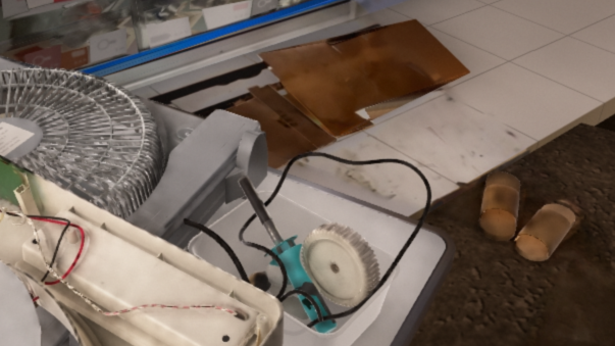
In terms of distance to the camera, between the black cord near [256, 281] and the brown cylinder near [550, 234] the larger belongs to the brown cylinder.
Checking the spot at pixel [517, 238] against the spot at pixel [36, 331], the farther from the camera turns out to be the spot at pixel [517, 238].
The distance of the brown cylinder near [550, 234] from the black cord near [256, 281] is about 4.2 ft.
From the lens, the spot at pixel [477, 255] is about 5.8 ft away.
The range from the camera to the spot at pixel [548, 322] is 5.2 ft.
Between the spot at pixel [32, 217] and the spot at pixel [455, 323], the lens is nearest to the spot at pixel [32, 217].
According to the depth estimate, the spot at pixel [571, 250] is 5.9 ft from the camera.
